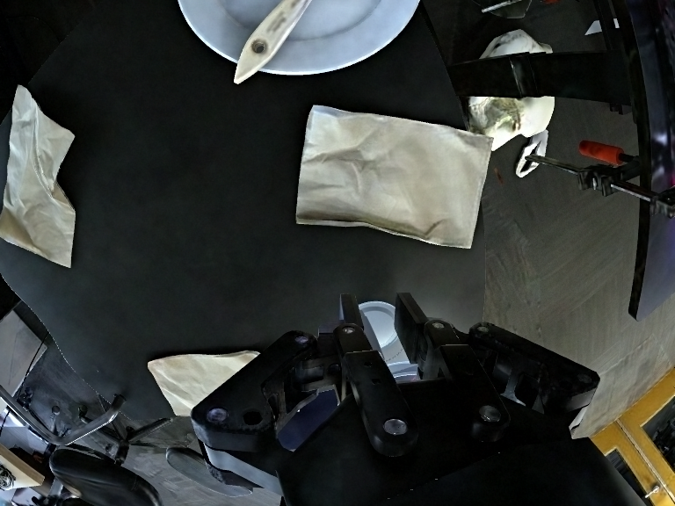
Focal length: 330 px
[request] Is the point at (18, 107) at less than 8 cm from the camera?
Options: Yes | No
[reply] No
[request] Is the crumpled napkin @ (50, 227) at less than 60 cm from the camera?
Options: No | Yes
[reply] Yes
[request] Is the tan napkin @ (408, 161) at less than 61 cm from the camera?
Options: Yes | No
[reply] Yes
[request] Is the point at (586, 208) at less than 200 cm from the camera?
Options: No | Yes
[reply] Yes
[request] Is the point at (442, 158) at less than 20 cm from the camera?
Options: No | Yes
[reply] No
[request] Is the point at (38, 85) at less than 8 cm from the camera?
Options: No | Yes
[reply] No
